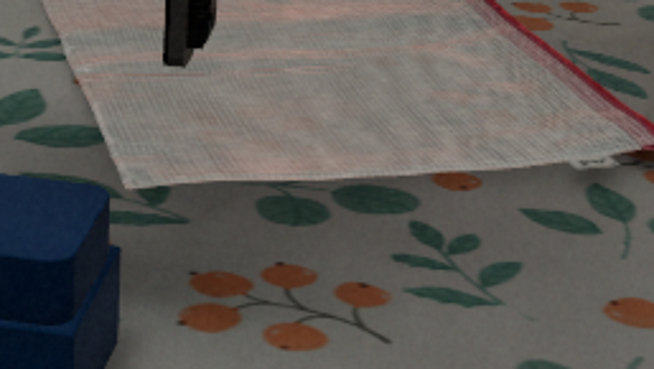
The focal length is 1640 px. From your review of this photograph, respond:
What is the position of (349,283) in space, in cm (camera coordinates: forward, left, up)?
(61.0, -0.8, -3.7)

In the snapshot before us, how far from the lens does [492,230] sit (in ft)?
2.183

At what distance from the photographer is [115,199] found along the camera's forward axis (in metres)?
0.663

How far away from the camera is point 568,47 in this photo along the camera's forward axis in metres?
0.896

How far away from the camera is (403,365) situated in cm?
55.7

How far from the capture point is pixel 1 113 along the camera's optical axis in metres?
0.741

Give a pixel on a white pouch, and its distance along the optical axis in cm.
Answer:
(327, 54), 83.1 cm

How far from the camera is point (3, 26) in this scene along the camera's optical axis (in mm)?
854

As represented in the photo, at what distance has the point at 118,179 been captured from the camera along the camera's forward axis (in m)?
0.683

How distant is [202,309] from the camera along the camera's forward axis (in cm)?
58.1

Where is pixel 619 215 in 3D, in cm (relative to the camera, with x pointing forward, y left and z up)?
(69.0, -12.1, -1.3)

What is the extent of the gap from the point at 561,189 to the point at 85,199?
0.261 meters

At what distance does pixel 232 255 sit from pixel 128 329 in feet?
0.240
